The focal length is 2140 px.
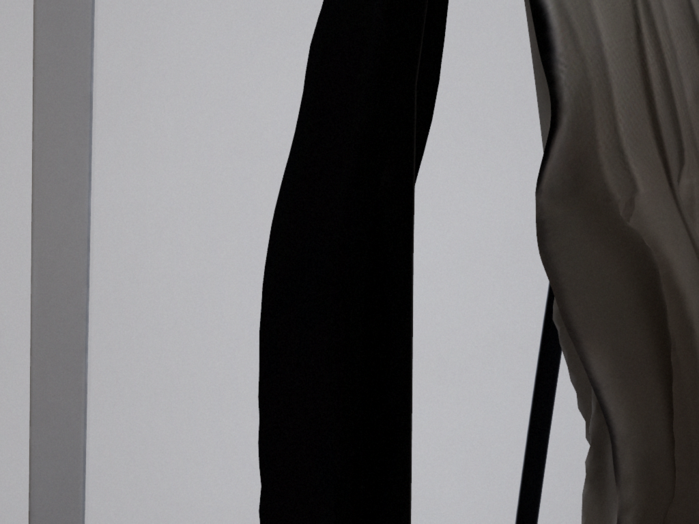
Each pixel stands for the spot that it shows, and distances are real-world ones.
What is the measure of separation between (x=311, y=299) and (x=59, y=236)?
114.6cm

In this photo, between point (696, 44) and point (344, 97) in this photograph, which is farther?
point (696, 44)

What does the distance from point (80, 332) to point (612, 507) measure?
116.9 cm

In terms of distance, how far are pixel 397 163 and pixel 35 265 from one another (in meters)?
1.16

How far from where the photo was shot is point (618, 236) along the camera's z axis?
56.6 cm

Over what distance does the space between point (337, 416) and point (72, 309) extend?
1165mm

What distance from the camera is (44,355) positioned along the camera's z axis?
171.3cm

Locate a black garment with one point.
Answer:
(304, 400)

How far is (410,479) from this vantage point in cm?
57.9

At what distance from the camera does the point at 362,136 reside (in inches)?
21.02

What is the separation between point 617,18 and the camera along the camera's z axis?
1.901 ft

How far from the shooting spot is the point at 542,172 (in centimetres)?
56.0

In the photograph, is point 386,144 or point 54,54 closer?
point 386,144

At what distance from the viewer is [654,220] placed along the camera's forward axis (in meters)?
0.58

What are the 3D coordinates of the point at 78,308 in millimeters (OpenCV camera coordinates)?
(-215, 37, 1701)

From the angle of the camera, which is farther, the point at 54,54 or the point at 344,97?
the point at 54,54

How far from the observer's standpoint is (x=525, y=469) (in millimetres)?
1492

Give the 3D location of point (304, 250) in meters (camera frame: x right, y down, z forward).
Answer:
(-0.012, -0.003, 0.556)
